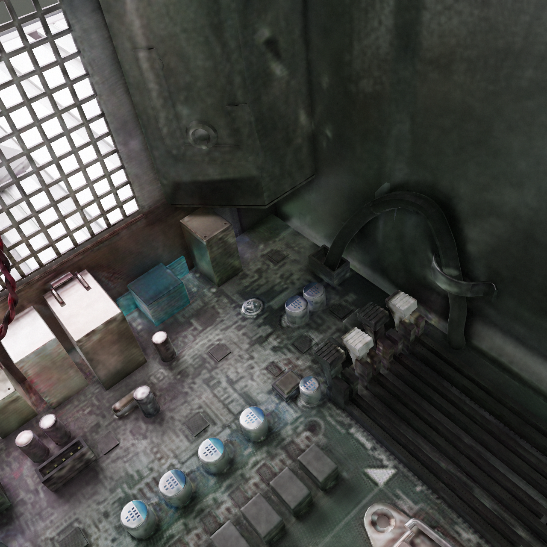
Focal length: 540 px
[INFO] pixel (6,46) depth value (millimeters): 440
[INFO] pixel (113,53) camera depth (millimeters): 151
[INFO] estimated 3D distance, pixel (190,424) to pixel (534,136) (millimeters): 125
